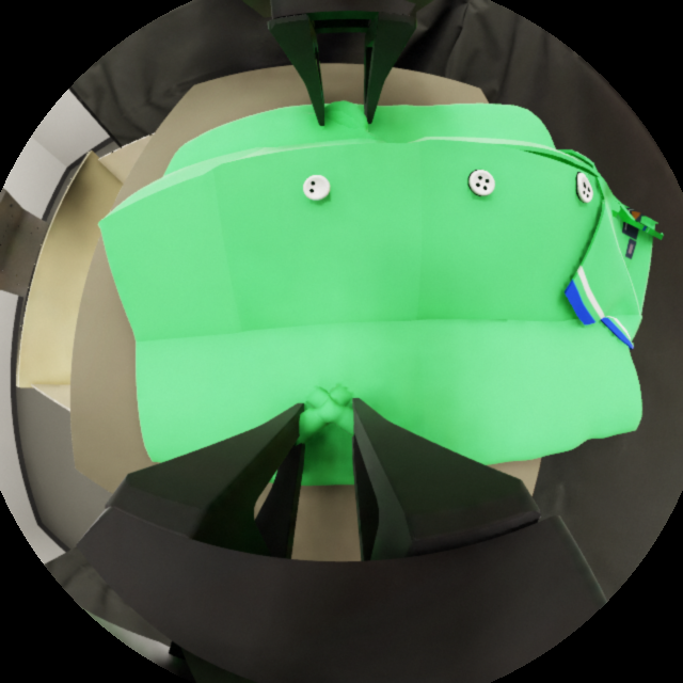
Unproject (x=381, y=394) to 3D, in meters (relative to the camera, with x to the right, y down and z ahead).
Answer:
(0.016, 0.022, 0.103)

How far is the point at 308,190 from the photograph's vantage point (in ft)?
0.28

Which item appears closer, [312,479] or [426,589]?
[426,589]

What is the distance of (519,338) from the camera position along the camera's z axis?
0.10m

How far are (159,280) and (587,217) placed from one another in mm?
207

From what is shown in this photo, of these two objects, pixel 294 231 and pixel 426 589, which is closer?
pixel 426 589

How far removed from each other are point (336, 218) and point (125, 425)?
0.582ft

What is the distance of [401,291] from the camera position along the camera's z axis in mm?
104

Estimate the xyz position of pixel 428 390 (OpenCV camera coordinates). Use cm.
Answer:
(3.9, 2.2, 10.8)

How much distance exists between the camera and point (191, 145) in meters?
0.14

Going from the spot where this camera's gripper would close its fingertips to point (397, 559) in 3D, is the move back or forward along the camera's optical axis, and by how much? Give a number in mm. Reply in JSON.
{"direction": "back", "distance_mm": 81}

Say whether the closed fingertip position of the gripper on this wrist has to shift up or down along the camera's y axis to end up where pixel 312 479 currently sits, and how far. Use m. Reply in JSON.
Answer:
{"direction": "down", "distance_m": 0.035}

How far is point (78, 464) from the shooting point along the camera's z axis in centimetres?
11.6

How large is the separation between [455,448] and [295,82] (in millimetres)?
329

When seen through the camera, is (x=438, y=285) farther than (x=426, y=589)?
Yes

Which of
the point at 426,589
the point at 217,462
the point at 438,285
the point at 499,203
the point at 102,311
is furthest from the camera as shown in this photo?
the point at 102,311

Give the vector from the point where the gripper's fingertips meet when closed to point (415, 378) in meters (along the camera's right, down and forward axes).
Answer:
(0.038, -0.013, 0.008)

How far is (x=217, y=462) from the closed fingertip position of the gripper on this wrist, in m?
0.06

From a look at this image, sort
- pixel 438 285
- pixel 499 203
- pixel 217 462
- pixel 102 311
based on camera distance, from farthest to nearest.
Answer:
pixel 102 311
pixel 438 285
pixel 499 203
pixel 217 462

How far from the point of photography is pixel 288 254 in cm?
10.0

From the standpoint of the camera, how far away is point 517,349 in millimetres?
103

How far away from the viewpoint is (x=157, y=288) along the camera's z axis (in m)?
0.11

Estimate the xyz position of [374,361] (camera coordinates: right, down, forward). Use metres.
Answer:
(0.014, 0.008, 0.107)

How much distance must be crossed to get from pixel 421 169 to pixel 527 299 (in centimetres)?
7.3

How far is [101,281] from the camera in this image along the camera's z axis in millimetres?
134

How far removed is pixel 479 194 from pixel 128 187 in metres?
0.27
